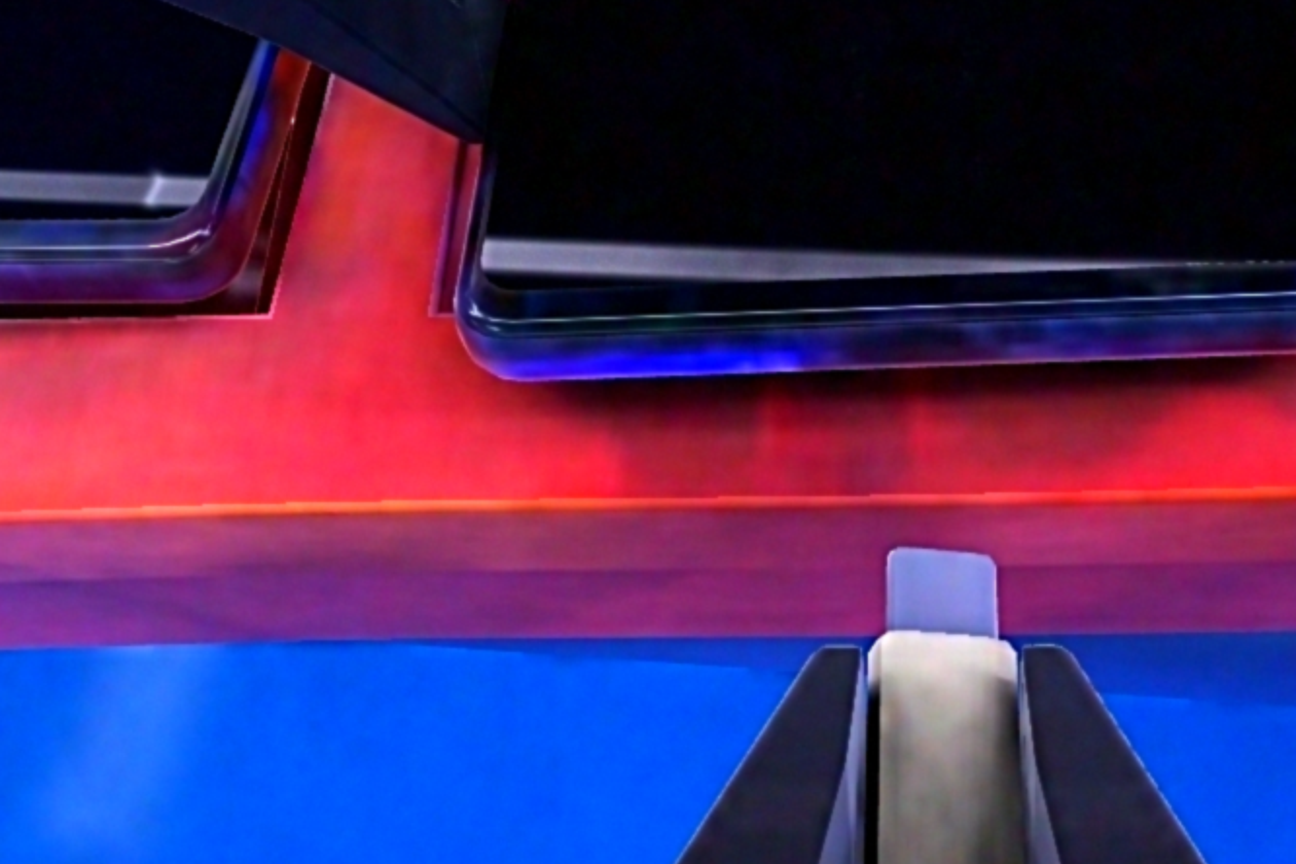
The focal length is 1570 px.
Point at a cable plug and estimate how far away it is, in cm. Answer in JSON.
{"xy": [954, 763], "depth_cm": 10.5}
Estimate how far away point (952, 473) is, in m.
0.14
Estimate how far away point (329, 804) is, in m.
0.91
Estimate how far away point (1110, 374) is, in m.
0.14
